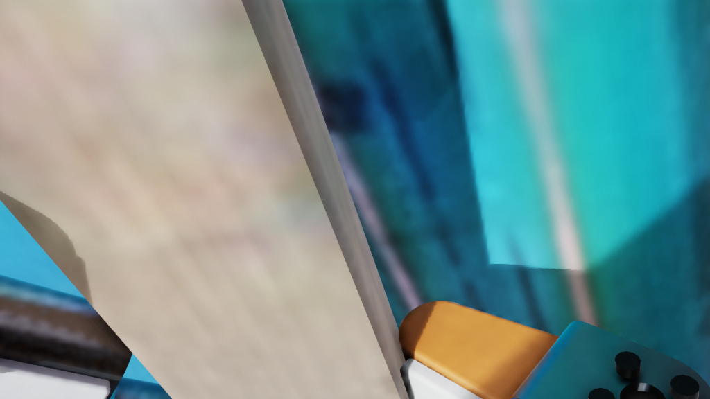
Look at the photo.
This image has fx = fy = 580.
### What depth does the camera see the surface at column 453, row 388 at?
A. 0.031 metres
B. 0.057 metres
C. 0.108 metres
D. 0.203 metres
C. 0.108 metres

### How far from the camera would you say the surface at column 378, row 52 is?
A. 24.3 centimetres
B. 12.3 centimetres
B. 12.3 centimetres

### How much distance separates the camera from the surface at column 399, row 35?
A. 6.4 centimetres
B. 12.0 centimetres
B. 12.0 centimetres

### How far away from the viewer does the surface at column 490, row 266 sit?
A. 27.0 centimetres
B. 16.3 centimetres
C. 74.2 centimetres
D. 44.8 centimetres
B. 16.3 centimetres

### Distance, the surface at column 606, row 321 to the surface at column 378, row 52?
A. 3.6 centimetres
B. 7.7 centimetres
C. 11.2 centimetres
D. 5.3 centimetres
C. 11.2 centimetres

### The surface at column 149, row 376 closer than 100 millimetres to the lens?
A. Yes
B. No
B. No

